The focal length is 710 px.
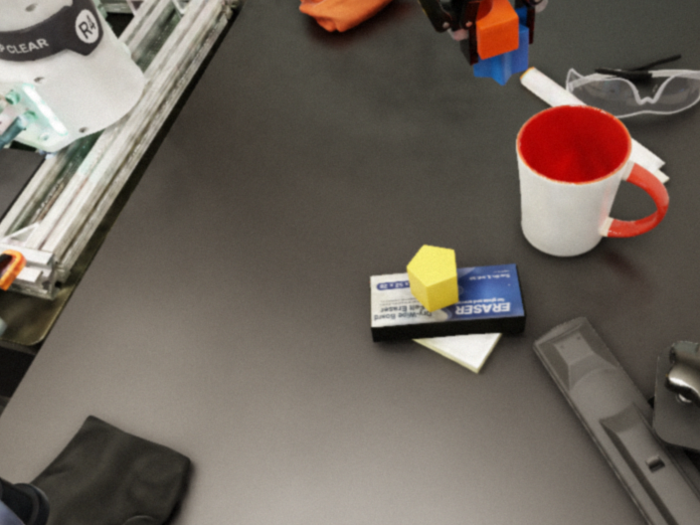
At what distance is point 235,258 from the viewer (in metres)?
0.700

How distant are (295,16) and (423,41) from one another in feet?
0.595

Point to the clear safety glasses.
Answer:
[621,101]

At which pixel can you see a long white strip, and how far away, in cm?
(559, 98), 74.2 cm

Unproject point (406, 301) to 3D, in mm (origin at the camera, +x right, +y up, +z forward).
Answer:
(47, -33, 594)

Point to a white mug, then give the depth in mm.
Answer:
(563, 156), 633 mm

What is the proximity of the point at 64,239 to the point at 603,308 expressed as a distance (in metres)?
0.551

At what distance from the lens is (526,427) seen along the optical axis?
55.4 cm

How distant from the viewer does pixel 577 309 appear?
0.605m

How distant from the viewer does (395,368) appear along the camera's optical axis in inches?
23.69

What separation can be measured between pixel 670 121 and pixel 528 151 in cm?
20.1

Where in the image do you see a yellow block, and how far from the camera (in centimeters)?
[429, 276], 55.7 centimeters

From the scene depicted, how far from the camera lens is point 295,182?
0.745 metres

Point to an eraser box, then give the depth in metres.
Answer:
(477, 297), 0.585 metres

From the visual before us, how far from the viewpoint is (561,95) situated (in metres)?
0.742

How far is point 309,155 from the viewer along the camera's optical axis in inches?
30.09

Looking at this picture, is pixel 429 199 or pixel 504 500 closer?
pixel 504 500

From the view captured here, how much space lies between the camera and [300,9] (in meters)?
0.883

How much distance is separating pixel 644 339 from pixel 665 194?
0.119 metres

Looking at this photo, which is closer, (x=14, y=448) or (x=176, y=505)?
(x=176, y=505)

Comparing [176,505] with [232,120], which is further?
[232,120]

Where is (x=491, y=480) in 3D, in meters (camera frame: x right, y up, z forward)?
(0.107, -0.165, 0.535)
